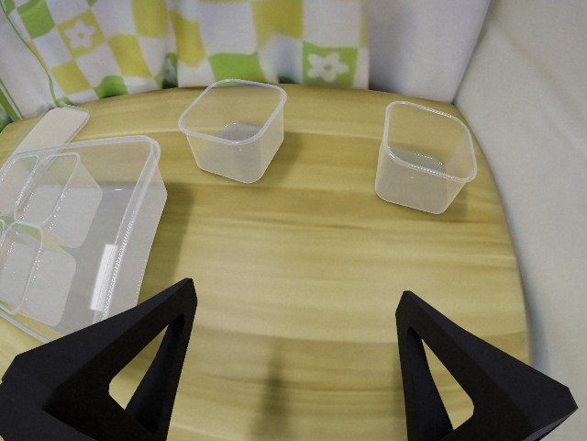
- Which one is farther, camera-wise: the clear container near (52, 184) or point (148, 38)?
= point (148, 38)
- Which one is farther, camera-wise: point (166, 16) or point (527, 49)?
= point (166, 16)
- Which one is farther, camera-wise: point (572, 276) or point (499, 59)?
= point (499, 59)
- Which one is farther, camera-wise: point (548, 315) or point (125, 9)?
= point (125, 9)
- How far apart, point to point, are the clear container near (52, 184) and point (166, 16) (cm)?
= 25.2
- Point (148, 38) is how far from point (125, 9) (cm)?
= 5.6
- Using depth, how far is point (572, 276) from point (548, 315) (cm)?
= 4.6
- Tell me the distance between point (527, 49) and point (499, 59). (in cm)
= 4.6
